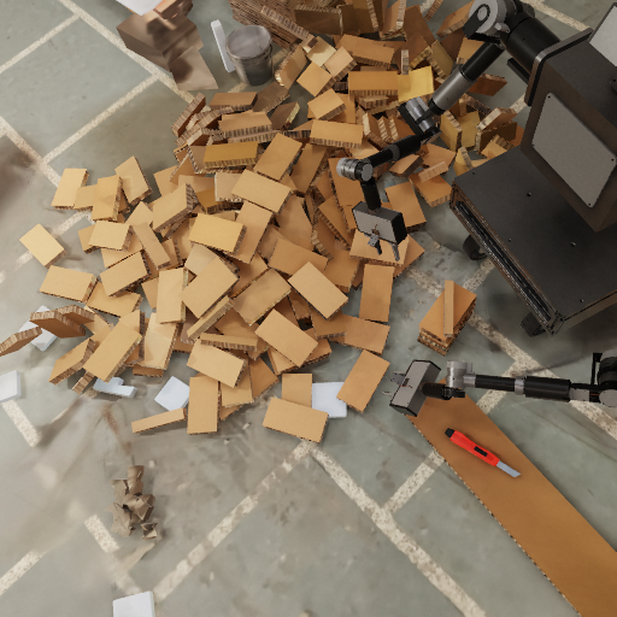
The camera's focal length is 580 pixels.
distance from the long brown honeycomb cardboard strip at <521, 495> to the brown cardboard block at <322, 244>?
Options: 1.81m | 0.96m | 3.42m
0.96m
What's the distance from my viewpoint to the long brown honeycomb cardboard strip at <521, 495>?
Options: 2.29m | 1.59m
1.59m
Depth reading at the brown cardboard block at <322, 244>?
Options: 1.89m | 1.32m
1.89m
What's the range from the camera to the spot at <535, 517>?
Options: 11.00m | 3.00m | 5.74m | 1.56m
1.56m
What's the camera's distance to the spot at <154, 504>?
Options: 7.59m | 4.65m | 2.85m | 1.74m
1.74m
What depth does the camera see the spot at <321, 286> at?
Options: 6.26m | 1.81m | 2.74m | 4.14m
1.81m
